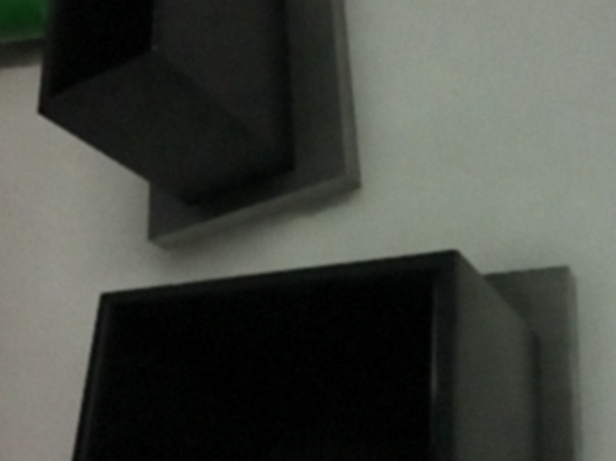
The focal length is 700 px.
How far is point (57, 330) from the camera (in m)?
0.156
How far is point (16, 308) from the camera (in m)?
0.164
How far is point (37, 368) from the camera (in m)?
0.155
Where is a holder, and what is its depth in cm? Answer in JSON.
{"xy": [210, 92], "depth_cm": 10.9}
